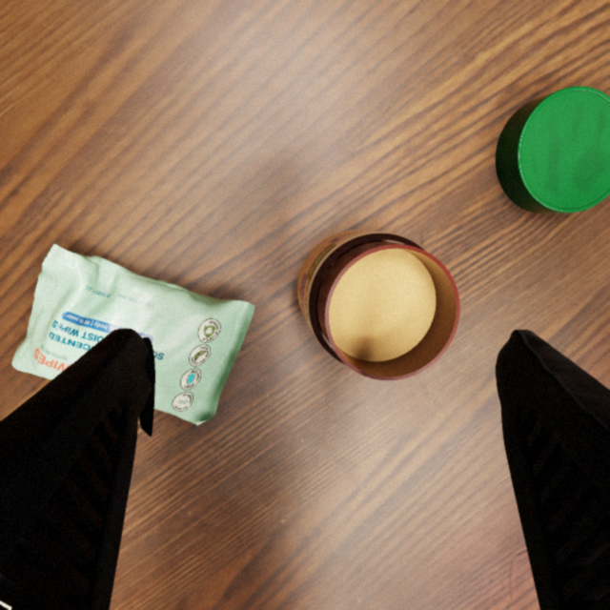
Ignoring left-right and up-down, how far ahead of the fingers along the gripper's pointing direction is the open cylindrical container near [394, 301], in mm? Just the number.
91
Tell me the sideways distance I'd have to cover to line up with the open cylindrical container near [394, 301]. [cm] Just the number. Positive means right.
+3.9
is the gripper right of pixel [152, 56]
yes
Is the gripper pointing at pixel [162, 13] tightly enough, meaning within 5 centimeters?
no
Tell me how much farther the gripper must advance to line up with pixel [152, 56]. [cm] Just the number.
19.6
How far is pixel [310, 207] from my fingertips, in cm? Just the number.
17.5
